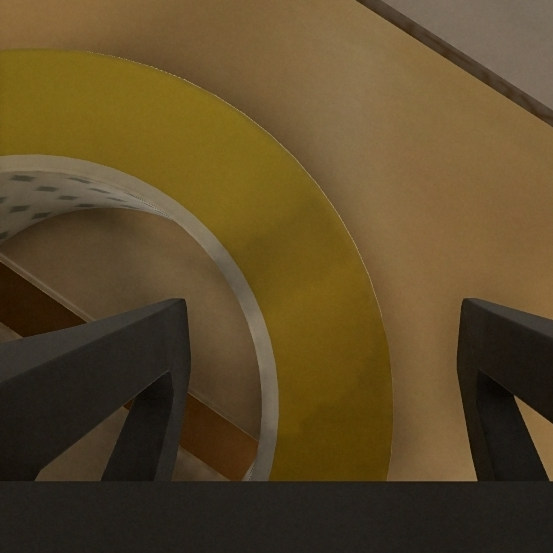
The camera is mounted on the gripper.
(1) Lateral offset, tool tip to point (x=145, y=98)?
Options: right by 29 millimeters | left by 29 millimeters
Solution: left by 29 millimeters
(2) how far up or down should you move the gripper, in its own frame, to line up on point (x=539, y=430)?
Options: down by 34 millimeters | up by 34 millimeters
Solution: down by 34 millimeters
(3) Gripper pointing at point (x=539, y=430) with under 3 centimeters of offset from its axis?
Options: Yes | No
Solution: No
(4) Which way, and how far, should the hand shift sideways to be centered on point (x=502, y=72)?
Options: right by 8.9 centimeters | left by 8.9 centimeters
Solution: right by 8.9 centimeters
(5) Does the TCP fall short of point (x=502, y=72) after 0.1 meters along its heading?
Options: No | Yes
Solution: Yes
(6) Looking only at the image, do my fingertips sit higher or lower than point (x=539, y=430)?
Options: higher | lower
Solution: higher
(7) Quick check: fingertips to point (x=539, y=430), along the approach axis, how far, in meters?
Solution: 0.016 meters
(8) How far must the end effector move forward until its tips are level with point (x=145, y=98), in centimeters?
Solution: 0.7 centimeters
